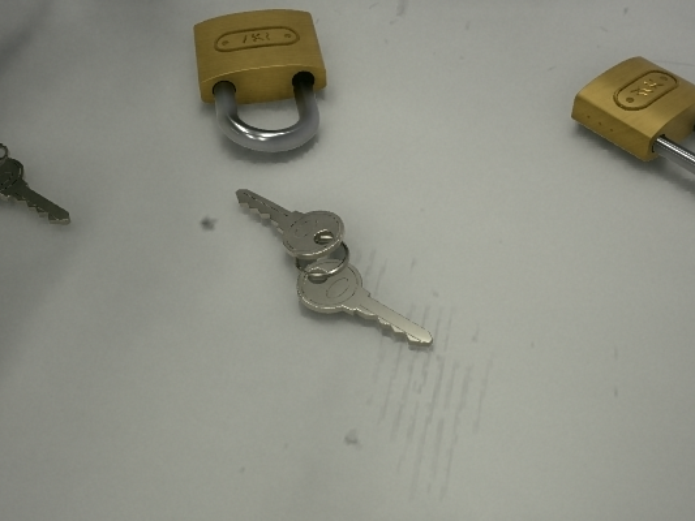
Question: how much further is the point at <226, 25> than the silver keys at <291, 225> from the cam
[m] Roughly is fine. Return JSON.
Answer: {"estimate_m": 0.05}

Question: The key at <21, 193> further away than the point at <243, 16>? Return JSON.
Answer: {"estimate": false}

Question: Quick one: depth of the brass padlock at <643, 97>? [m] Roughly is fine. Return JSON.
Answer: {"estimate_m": 0.25}

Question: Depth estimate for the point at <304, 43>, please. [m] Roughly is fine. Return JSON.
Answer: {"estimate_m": 0.27}

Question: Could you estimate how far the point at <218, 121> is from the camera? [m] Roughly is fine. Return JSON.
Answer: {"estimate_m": 0.26}

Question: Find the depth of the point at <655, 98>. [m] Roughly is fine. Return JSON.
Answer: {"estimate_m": 0.25}

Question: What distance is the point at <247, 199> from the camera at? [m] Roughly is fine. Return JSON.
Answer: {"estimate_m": 0.24}

